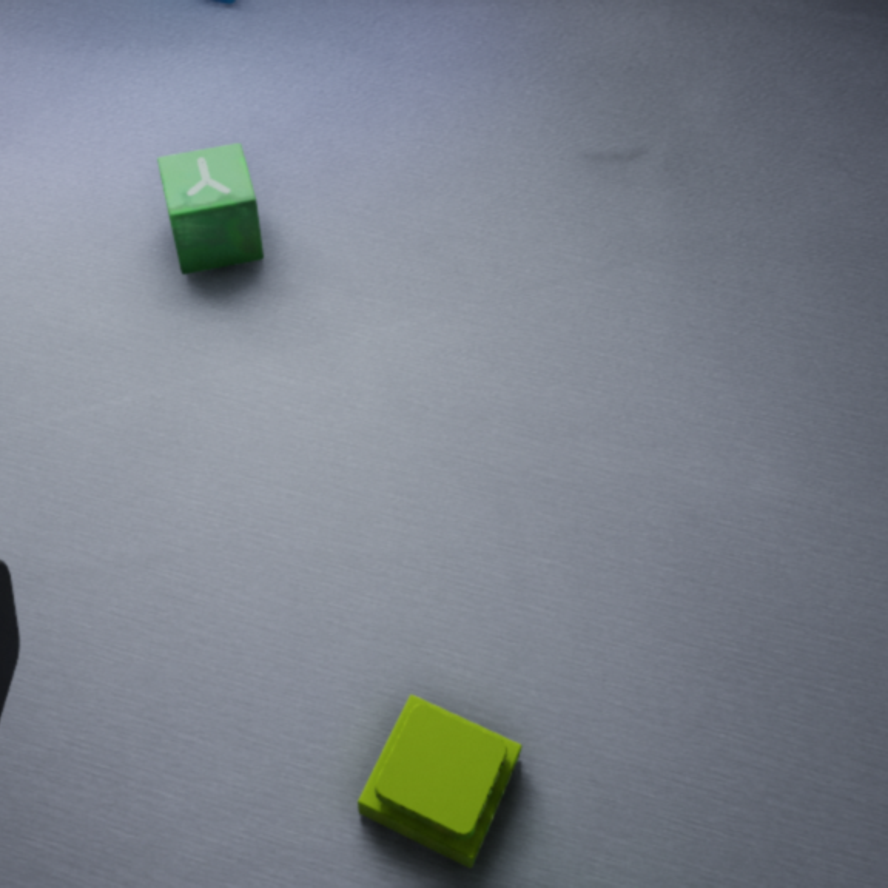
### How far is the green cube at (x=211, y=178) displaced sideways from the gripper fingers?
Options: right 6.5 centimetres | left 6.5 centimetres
left 6.5 centimetres

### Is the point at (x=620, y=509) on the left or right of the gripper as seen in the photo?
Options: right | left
right

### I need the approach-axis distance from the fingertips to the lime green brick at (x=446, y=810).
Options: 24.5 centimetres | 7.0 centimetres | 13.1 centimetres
13.1 centimetres

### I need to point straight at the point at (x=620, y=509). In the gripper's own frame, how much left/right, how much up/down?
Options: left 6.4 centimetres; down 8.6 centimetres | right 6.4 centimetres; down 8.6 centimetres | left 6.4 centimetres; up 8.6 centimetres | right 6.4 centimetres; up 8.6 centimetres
right 6.4 centimetres; down 8.6 centimetres

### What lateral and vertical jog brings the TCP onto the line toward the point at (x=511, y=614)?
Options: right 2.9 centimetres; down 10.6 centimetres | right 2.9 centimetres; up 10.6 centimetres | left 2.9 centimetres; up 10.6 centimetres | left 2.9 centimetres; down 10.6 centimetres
right 2.9 centimetres; down 10.6 centimetres

